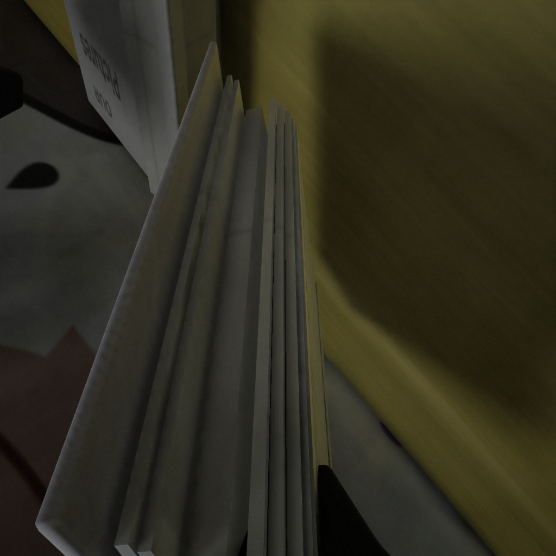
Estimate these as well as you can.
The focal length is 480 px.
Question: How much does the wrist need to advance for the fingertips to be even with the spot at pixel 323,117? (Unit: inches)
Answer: 5.5 in forward.

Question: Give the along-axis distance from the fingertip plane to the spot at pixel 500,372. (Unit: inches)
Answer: 4.2 in or so.

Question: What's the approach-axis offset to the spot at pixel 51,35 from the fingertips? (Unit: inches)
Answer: 12.9 in from the fingertips.

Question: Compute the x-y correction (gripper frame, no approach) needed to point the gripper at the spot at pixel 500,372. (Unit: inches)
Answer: Shift 3.7 in right and 1.3 in down.

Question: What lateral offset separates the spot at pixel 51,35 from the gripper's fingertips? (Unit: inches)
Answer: That's 7.5 in left.

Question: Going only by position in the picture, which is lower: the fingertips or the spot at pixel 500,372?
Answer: The fingertips are lower in the picture.

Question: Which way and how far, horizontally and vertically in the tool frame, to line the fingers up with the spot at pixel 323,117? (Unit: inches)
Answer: It's 0.5 in right and 3.0 in up.

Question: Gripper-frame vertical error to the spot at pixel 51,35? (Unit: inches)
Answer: Go 5.2 in up.

